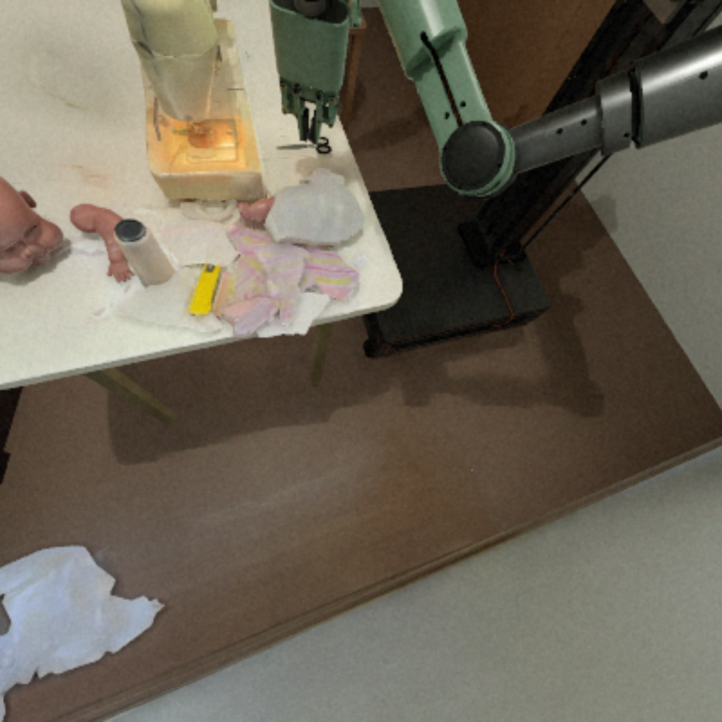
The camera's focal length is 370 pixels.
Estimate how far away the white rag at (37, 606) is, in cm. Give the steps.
Real size ≈ 32.7 cm
Edges: (11, 563), (74, 667)
Size in the image = √((74 - 11)² + (667 - 563)²) = 122 px
Depth = focal length × real size / size in the image = 370 × 32.7 / 122 = 99.2 cm
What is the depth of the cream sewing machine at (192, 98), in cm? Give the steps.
Real size ≈ 17.2 cm
Edges: (146, 106), (245, 90)
Size in the image = √((245 - 146)² + (106 - 90)²) = 100 px
Depth = focal length × real size / size in the image = 370 × 17.2 / 100 = 63.6 cm
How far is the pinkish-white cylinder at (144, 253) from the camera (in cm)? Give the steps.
Real size ≈ 10.1 cm
Edges: (124, 220), (162, 283)
Size in the image = √((162 - 124)² + (283 - 220)²) = 74 px
Depth = focal length × real size / size in the image = 370 × 10.1 / 74 = 50.5 cm
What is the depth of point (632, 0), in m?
0.67
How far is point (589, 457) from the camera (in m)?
1.42
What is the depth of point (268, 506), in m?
1.19
